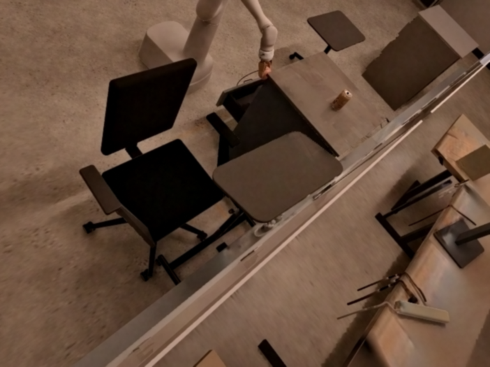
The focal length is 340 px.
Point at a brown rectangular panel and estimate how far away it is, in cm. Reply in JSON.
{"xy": [472, 161], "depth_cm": 247.4}
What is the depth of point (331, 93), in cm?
210.5
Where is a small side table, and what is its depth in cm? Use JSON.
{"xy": [257, 172], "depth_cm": 141.4}
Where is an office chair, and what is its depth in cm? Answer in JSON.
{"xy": [150, 102], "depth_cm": 150.6}
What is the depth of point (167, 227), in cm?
167.1
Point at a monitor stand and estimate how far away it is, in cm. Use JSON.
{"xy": [457, 245], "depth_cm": 208.3}
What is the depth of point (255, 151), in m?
1.489
